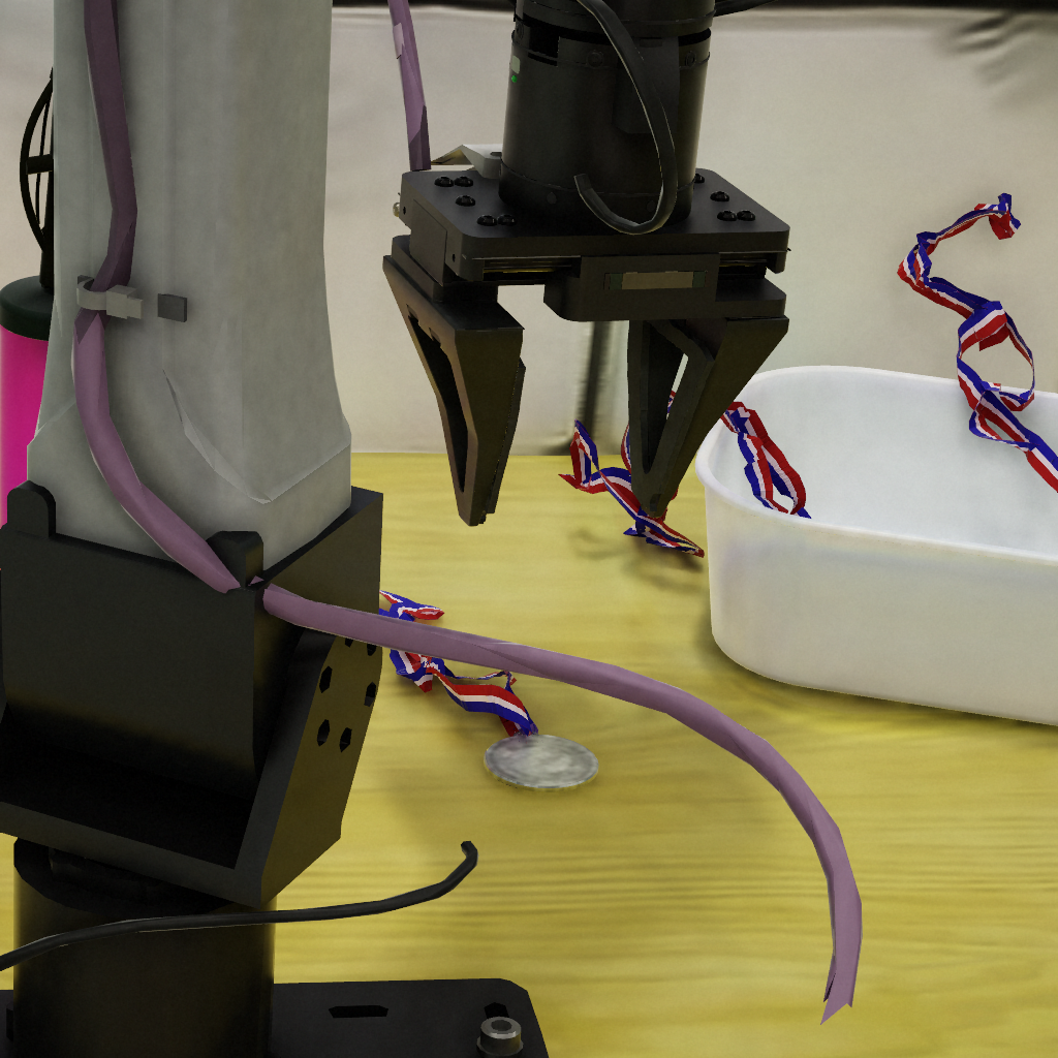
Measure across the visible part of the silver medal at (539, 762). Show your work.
True size ≈ 3.7 cm
Edges: (484, 752), (597, 774)
Apparent size = √((597 − 484)² + (774 − 752)²) = 115 px
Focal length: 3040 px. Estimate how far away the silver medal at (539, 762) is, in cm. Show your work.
Distance = focal length × true size / apparent size = 3040 × 3.7 / 115 = 97.8 cm
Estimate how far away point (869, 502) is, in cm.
115.2
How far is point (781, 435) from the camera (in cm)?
113.8
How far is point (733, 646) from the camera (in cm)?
104.4
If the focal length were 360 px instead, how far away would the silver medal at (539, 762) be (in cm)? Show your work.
Distance = focal length × true size / apparent size = 360 × 3.7 / 115 = 11.6 cm
